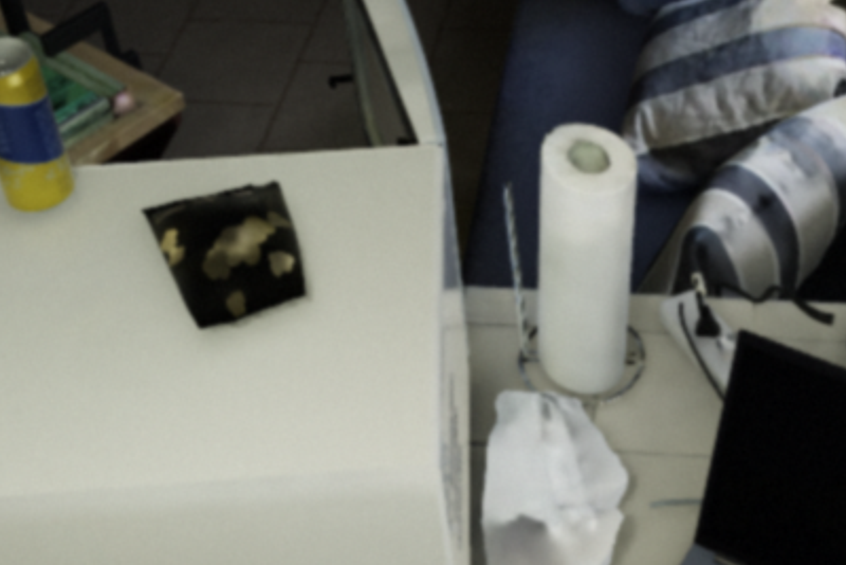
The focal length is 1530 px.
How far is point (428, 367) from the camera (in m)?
1.138
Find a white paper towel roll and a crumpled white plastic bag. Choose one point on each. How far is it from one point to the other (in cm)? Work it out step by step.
White paper towel roll: at (599, 174), depth ≈ 134.3 cm
Crumpled white plastic bag: at (548, 525), depth ≈ 133.5 cm
Difference in the image plane ≈ 30.9 cm
Depth difference = 134.3 - 133.5 = 0.8 cm
Distance = sqrt(difference in the image plane^2 + depth difference^2) = sqrt(30.9^2 + 0.8^2) = 30.9 cm
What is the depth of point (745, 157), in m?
1.996
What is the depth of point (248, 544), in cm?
110.7
